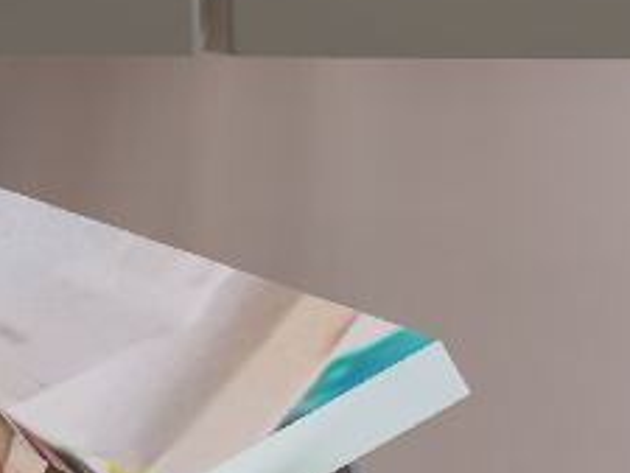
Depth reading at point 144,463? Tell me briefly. Around 0.343 m.
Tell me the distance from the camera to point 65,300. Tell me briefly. Somewhere near 0.392 m.
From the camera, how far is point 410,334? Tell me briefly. About 0.337 m from the camera.
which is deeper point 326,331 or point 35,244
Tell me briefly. Point 35,244, by depth.
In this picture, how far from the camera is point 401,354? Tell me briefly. 0.334 m, roughly.
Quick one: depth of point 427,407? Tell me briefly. Looks like 0.338 m.
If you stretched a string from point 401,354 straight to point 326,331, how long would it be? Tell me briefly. About 0.018 m.
